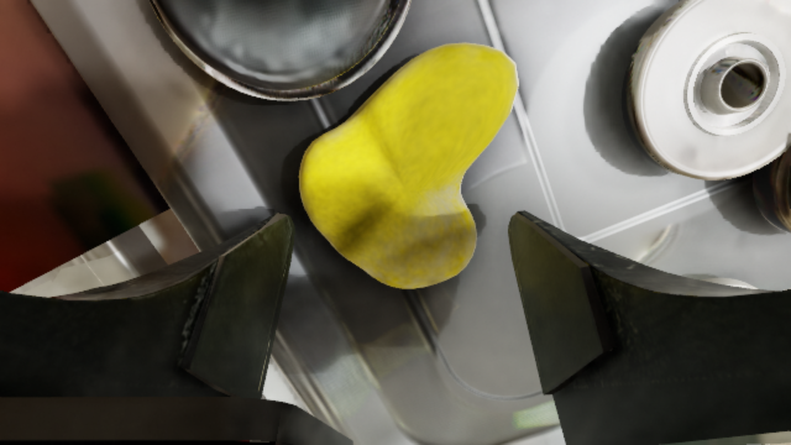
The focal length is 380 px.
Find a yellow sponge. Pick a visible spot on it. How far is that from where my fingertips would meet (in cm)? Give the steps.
Where the fingertips would meet: at (398, 210), depth ≈ 14.5 cm
Yellow sponge: at (412, 181), depth ≈ 14.7 cm
Ahead = object depth − fingertip depth = 14.7 − 14.5 = 0.2 cm
Right of the fingertips ≈ 0.5 cm
Down from the fingertips ≈ -1.1 cm
Straight-line distance = √(ahead² + right² + down²) = √(0.2² + 0.5² + (-1.1)²) = 1.2 cm
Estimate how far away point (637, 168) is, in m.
0.16
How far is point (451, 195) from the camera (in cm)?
14.9
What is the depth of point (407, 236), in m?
0.15
